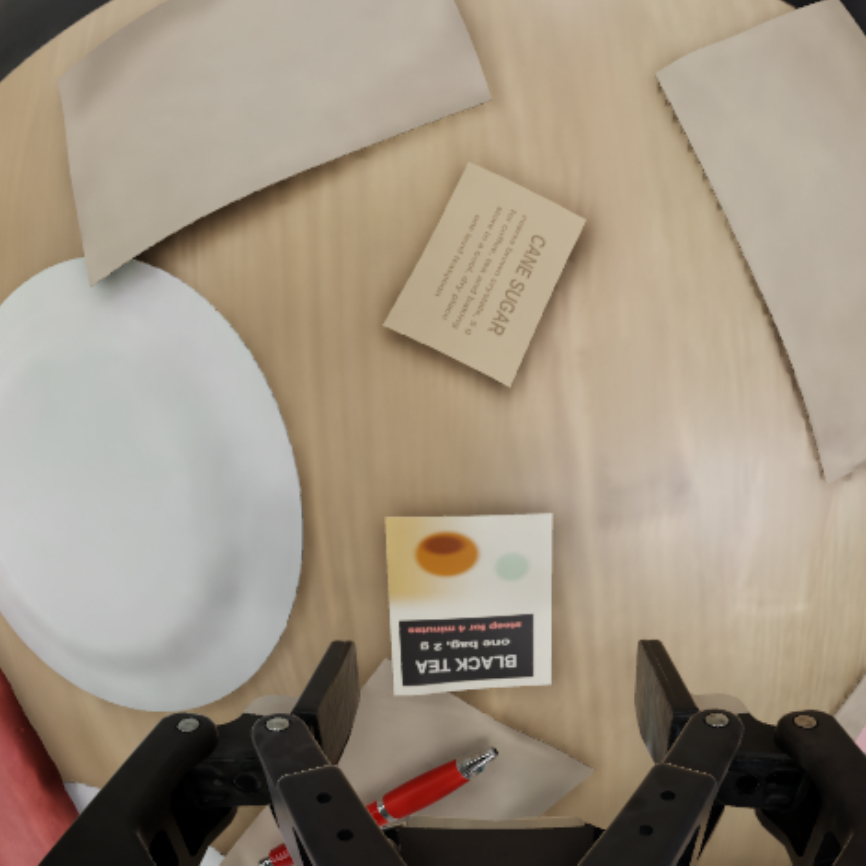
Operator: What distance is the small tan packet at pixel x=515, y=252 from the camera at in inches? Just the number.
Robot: 7.0
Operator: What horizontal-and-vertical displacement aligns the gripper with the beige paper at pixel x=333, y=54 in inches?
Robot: left: 2.3, up: 7.8
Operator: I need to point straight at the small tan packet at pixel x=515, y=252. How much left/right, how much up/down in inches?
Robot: right: 0.2, up: 4.7
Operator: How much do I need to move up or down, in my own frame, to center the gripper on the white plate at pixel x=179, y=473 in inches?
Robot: up: 1.9
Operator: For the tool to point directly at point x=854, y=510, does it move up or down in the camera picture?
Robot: up
